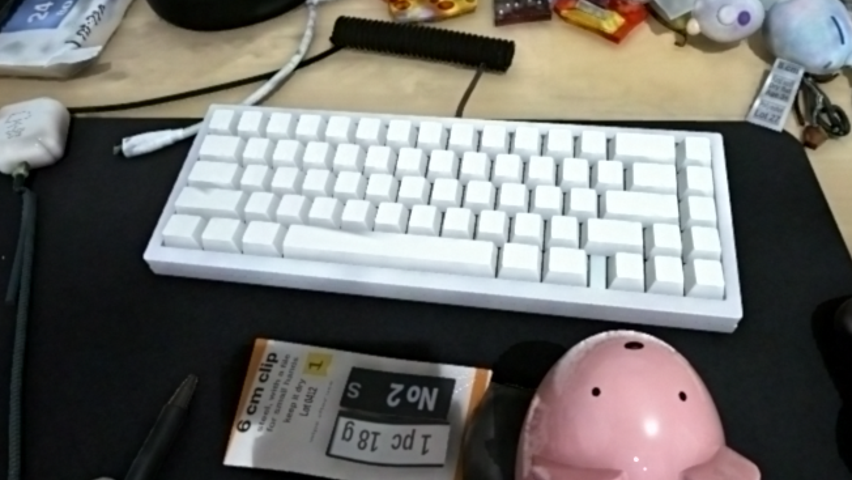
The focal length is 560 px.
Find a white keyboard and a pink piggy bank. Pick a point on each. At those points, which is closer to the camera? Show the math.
White keyboard: pixel (467, 179), depth ≈ 32.3 cm
Pink piggy bank: pixel (574, 461), depth ≈ 17.3 cm
Compare the depths: 17.3 < 32.3
Closer: pink piggy bank
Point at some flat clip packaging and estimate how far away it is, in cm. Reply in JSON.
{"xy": [454, 437], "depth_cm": 25.4}
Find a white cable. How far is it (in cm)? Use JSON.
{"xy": [157, 141], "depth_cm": 38.9}
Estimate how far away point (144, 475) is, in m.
0.252
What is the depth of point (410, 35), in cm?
43.3
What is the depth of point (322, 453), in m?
0.257
